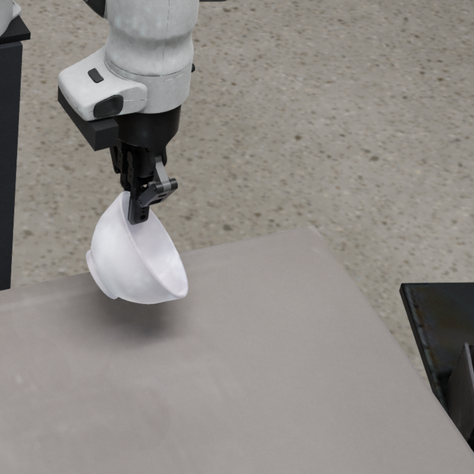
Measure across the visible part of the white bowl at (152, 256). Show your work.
True span ≈ 11.1 cm
Opposite edges: (104, 212), (158, 302)
Span in the image = √((158 − 104)² + (302 − 212)²) = 105 px
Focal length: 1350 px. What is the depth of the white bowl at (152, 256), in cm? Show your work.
Depth = focal length × true span ÷ span in the image = 1350 × 11.1 ÷ 105 = 142.7 cm
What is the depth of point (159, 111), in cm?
133.9
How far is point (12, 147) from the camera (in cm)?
200.2
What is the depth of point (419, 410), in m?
1.448
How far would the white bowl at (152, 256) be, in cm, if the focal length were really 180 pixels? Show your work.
Depth = focal length × true span ÷ span in the image = 180 × 11.1 ÷ 105 = 19.0 cm
